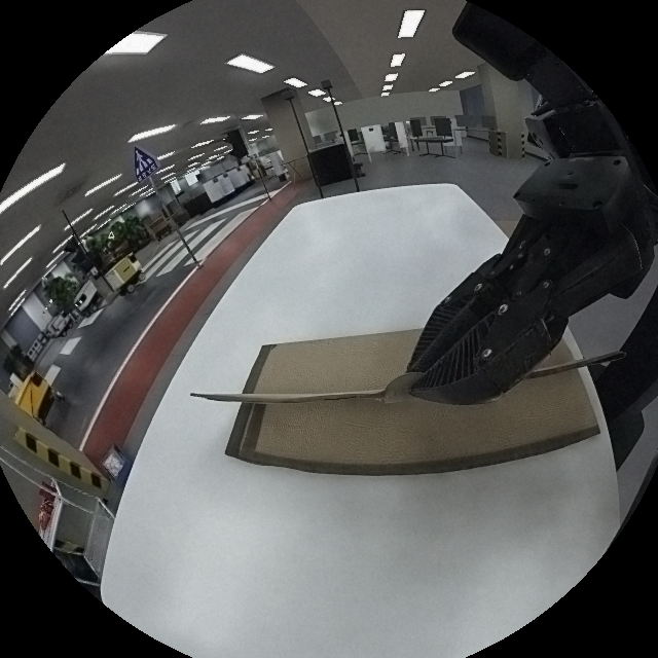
As the crow flies, the surface at column 529, row 137 to the brown folded panel at pixel column 373, row 417 is 0.488 m.
The estimated depth of the surface at column 471, row 453 from the camera is 0.168 m.
Of the surface at column 433, row 440 and the brown folded panel at pixel column 373, row 417, the one sitting further away is the brown folded panel at pixel column 373, row 417.
The camera is separated from the surface at column 306, row 416 by 0.240 m.
The surface at column 306, row 416 and the surface at column 433, row 440 sit about 0.126 m from each other.
From where the picture was taken, the surface at column 341, row 501 is about 0.176 m away.
As the crow flies, the surface at column 471, row 453 to the surface at column 532, row 350 is 0.137 m.
The distance between the lens and the surface at column 529, row 137 is 0.212 m.
